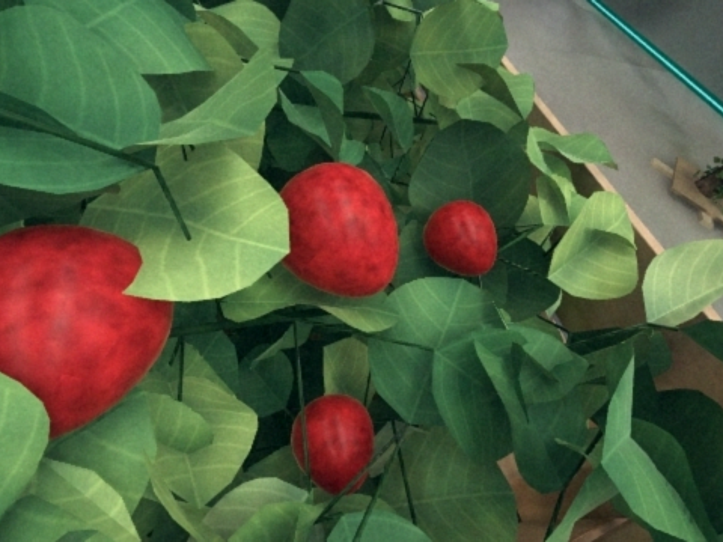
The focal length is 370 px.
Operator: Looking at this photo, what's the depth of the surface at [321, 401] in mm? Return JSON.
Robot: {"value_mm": 115}
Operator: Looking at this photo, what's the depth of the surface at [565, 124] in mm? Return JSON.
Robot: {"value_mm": 1669}
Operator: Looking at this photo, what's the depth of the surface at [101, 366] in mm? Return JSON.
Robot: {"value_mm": 68}
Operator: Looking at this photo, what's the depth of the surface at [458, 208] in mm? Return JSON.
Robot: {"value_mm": 128}
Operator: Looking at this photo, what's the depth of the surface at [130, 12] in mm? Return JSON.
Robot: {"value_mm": 90}
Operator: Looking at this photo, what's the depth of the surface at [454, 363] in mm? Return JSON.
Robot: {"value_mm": 111}
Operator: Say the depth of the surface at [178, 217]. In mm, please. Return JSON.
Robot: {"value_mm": 78}
